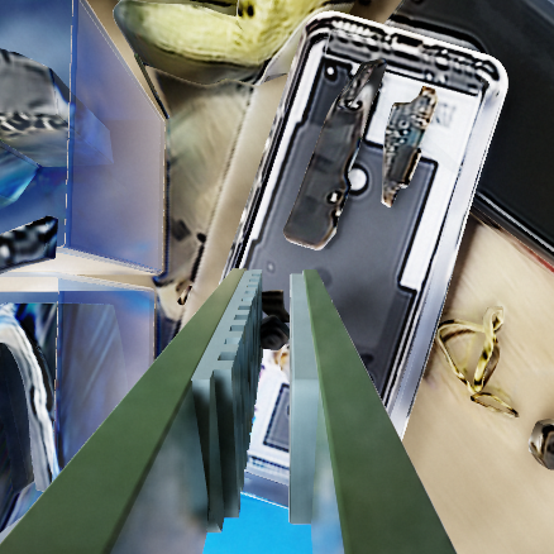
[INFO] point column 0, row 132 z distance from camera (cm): 11
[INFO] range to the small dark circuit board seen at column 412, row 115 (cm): 12
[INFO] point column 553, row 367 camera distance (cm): 12
